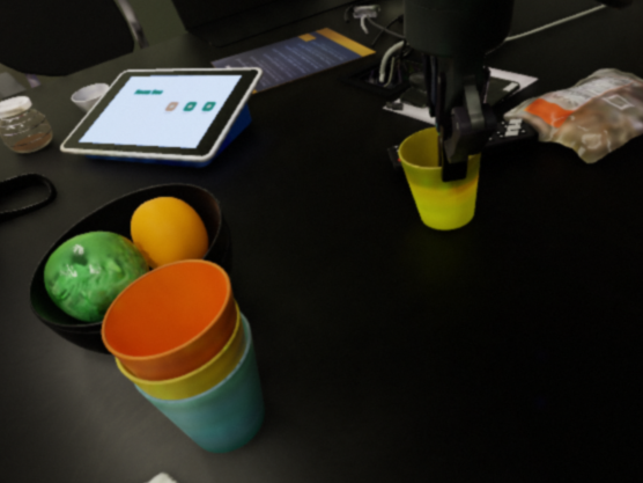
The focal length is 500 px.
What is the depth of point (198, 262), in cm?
32.1
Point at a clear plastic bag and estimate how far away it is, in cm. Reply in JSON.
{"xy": [574, 121], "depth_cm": 57.8}
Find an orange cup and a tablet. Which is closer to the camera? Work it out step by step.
Orange cup: at (192, 319), depth ≈ 34.9 cm
Tablet: at (161, 110), depth ≈ 72.6 cm
Compare the depths: 34.9 < 72.6
Closer to the camera: orange cup
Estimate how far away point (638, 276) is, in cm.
43.1
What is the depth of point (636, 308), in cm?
40.6
